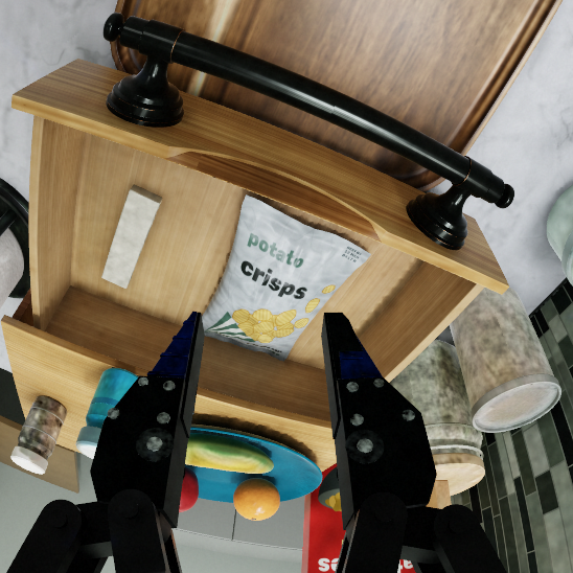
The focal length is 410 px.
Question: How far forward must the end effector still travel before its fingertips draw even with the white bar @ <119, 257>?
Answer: 204 mm.

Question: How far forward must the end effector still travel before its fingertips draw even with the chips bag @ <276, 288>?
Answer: 173 mm.

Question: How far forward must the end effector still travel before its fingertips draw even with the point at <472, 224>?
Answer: 177 mm.

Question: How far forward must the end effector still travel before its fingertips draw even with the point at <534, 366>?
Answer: 102 mm.

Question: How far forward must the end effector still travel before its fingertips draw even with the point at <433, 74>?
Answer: 218 mm.

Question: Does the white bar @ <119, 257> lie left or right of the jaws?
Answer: Left.

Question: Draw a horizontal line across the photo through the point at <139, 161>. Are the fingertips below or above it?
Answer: Below.

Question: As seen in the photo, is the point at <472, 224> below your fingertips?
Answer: No.

